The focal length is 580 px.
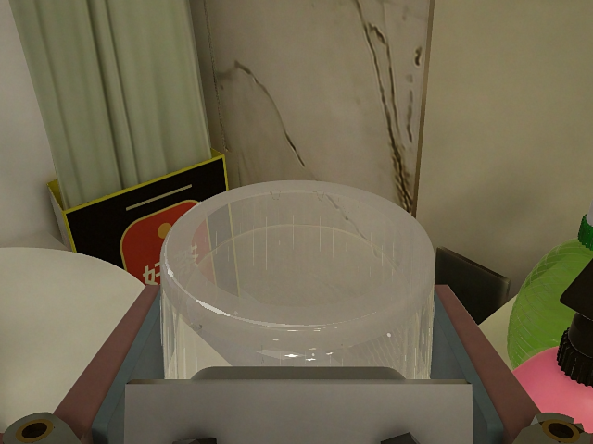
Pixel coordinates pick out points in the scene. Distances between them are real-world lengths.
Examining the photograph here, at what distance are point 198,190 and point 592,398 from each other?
2.414 feet

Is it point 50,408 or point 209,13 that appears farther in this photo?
point 209,13

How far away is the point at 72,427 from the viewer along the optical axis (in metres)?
0.107

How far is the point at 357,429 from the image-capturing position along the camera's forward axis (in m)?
0.045

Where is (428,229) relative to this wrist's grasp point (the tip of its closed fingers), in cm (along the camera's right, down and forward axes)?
(15.7, -1.5, 51.3)

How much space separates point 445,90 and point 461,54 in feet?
0.140

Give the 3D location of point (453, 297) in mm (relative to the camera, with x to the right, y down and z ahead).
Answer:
(43, 20, 157)

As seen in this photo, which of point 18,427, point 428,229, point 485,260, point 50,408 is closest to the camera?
point 18,427

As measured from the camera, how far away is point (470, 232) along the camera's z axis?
2.106ft

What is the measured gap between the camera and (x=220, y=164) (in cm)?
93.2

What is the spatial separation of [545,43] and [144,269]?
2.123ft

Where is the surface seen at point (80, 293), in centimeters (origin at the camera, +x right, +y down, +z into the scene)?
(-18.7, 6.2, 49.9)

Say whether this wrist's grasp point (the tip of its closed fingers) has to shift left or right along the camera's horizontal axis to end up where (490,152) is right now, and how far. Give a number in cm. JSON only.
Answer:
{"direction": "right", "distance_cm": 19.6}

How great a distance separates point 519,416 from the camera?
0.360 feet

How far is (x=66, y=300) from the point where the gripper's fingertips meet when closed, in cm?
37.4

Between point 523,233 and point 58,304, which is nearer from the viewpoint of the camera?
point 58,304

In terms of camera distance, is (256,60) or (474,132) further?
(256,60)

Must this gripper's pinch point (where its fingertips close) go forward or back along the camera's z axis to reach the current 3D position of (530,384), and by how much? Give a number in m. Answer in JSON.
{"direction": "forward", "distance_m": 0.098}

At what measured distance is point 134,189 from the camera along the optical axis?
83.6 cm

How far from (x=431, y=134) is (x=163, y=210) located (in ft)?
1.446

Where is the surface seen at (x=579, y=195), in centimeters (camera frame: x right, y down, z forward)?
(25.8, -2.4, 52.7)

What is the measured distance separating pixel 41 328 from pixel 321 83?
448 mm

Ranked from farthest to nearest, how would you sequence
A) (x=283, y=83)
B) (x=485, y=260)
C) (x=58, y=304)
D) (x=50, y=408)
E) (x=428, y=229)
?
(x=283, y=83) > (x=428, y=229) > (x=485, y=260) > (x=58, y=304) > (x=50, y=408)

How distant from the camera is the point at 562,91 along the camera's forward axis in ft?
1.649

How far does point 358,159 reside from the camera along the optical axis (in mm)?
738

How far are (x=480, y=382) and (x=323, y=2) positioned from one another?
0.631 meters

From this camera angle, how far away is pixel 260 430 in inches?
1.76
